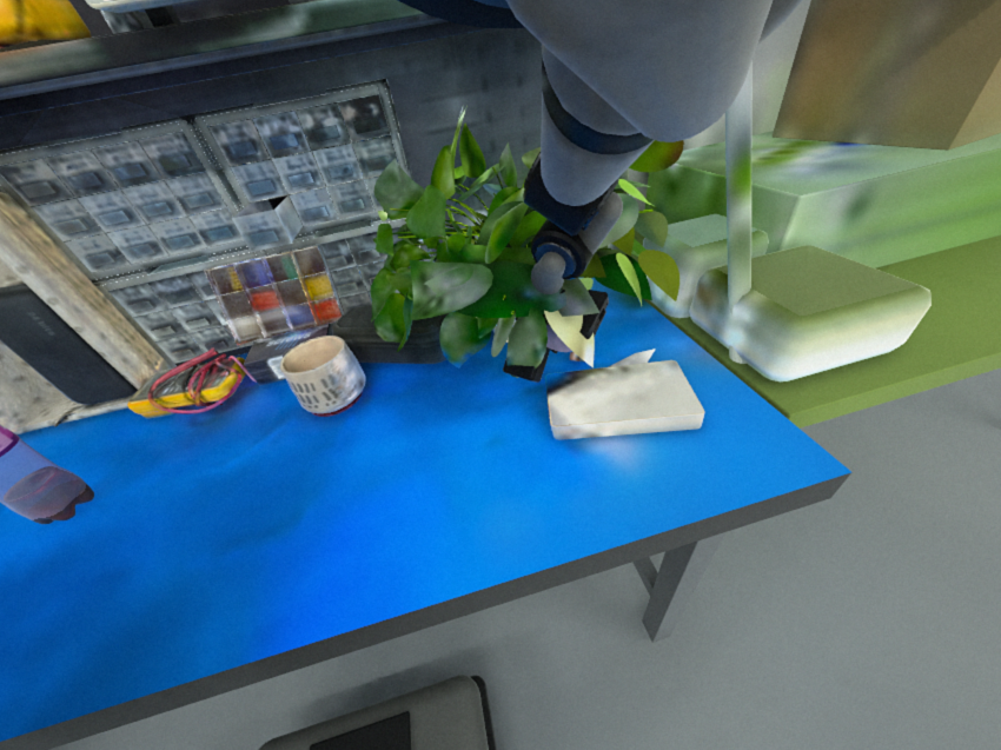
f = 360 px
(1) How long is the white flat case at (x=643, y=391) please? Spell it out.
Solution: eighteen centimetres
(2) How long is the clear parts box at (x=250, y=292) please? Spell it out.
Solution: twenty centimetres
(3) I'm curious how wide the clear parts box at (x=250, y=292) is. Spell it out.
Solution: thirteen centimetres
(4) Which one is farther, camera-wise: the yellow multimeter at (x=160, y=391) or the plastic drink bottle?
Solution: the yellow multimeter
